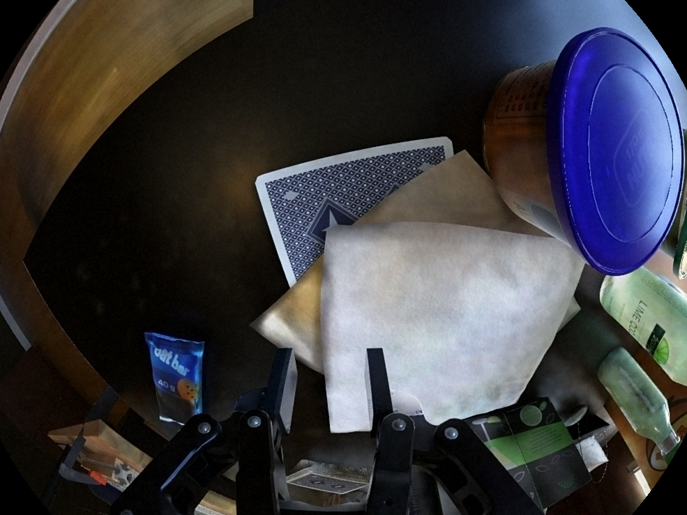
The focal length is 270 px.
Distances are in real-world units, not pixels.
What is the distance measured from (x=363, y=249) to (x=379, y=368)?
53 mm

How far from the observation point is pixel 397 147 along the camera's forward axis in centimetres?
10.4

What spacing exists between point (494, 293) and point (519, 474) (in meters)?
0.164

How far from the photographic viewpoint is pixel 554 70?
1.68 inches

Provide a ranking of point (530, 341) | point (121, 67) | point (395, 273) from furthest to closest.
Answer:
1. point (121, 67)
2. point (530, 341)
3. point (395, 273)

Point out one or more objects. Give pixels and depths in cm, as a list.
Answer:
- playing card (304, 186): 11.1 cm
- blue snack packet (180, 382): 14.8 cm
- green capped bottle (618, 371): 15.4 cm

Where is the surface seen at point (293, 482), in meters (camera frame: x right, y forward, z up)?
(-0.060, 0.236, -0.273)

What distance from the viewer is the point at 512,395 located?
176mm

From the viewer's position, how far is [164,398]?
15.9 centimetres

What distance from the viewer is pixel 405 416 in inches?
3.19

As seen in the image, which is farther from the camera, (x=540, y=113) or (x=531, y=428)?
(x=531, y=428)

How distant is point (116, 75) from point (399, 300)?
1286mm

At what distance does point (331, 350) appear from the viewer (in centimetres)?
14.3

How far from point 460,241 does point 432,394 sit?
0.115m

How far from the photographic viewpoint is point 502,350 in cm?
15.0

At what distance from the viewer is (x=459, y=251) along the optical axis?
0.387ft

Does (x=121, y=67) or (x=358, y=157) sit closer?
(x=358, y=157)

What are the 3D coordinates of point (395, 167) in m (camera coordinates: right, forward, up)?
(0.022, 0.107, 0.038)
